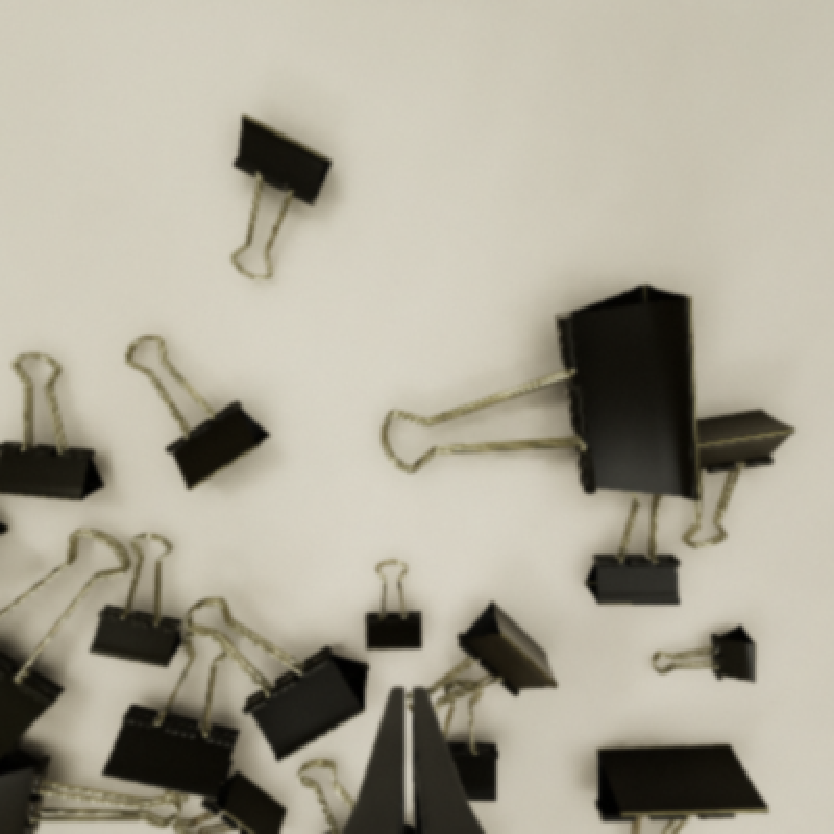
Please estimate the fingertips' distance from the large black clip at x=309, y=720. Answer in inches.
approx 2.4 in

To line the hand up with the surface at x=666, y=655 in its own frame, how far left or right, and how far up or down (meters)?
To center the surface at x=666, y=655 on the tool axis, the gripper moves 0.094 m to the right and 0.029 m down.

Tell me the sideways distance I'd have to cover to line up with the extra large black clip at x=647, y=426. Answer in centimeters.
5.9 cm to the right to line up with the extra large black clip at x=647, y=426.

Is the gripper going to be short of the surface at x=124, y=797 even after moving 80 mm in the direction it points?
No.

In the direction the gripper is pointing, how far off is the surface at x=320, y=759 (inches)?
I'd say 1.6 in.

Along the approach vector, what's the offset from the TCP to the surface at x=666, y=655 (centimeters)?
About 3.9 cm, forward only.

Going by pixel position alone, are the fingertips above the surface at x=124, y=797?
Yes.

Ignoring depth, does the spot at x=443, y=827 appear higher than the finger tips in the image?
No.

